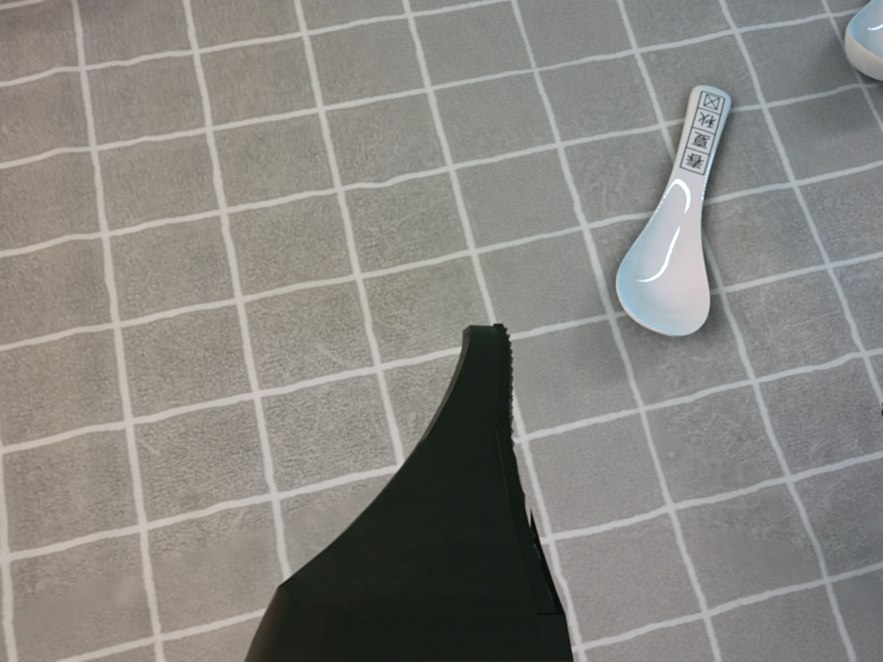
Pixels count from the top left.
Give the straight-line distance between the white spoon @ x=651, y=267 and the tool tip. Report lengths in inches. About 7.0 in.
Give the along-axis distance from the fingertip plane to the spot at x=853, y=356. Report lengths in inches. About 5.5 in.
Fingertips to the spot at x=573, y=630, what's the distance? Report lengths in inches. About 6.6 in.
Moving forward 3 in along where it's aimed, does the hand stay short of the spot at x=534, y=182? Yep.
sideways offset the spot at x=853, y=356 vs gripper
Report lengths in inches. Right 4.8 in.
